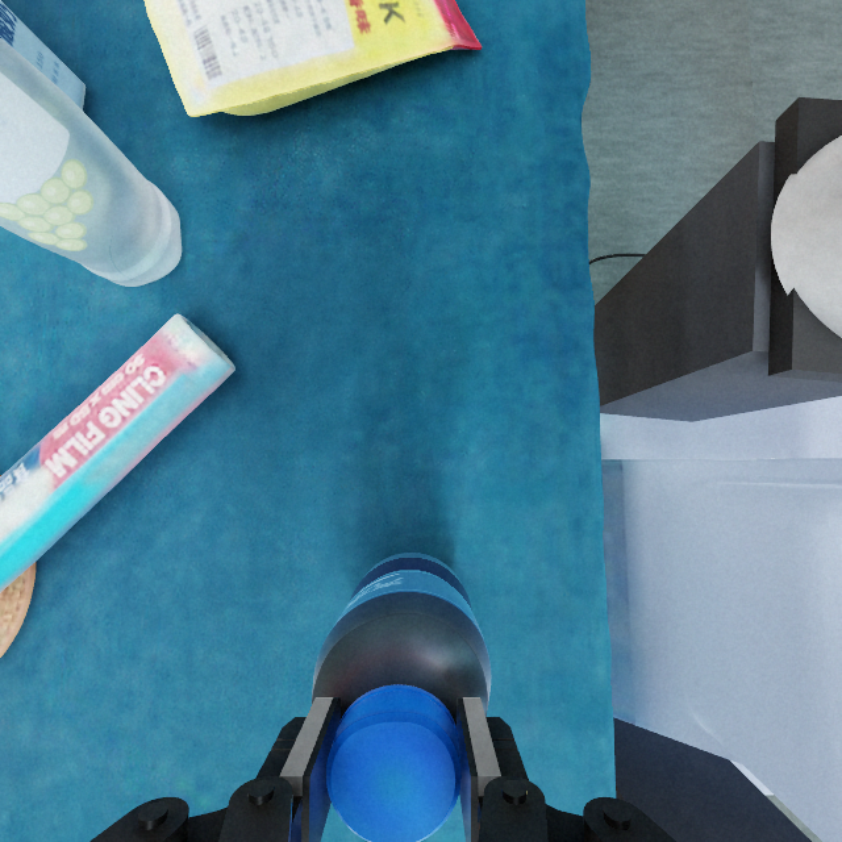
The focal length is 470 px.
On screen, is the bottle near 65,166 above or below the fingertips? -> above
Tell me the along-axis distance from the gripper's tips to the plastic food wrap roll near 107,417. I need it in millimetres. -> about 119 millimetres
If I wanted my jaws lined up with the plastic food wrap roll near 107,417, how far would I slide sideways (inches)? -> 6.4 inches to the left
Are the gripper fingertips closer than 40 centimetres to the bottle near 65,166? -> yes
